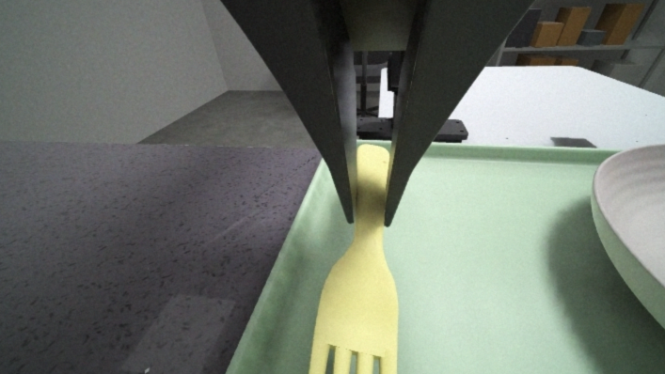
Please determine how far apart the yellow fork at (350, 309) and pixel (245, 261) are. Give it in cm. Tell me briefly.
I'd say 8.7 cm.
Less than 20 cm from the camera: is that where pixel (179, 342) is?
yes
Guess how far pixel (625, 366) is from the lens. Give it in cm. Tell me briefly.
It's 8.9 cm away.
the depth at pixel (546, 211)? Give it in cm. Tell me briefly.
I'd say 15.7 cm.
How far is pixel (546, 211) to pixel (362, 284)? Give it in cm. Tell me briefly.
Best guess: 15.0 cm.
